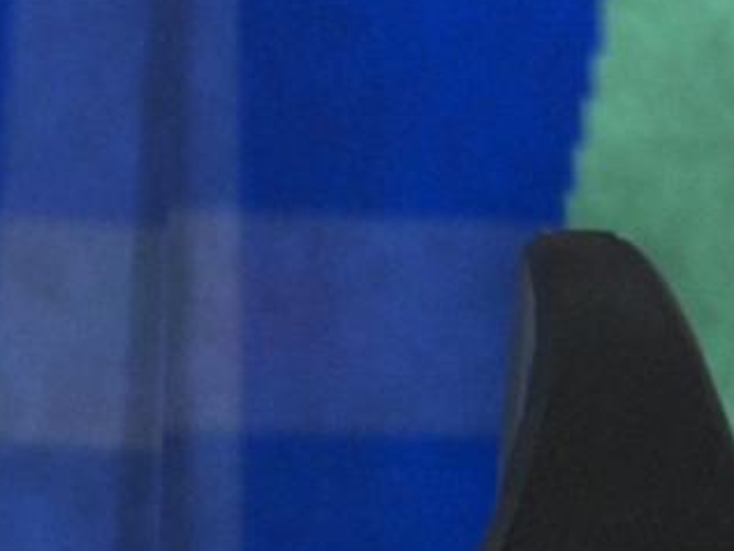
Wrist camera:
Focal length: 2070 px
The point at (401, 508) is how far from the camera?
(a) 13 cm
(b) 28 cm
a
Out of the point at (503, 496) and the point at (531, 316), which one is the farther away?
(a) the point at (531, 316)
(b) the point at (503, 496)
a
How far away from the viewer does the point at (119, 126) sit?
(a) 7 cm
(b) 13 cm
b
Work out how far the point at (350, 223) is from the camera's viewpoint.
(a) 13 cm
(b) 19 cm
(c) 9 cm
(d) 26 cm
a
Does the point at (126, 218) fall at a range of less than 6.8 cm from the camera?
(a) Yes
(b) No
b
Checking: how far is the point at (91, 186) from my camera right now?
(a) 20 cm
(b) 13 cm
b
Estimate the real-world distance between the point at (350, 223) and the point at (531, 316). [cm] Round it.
3 cm
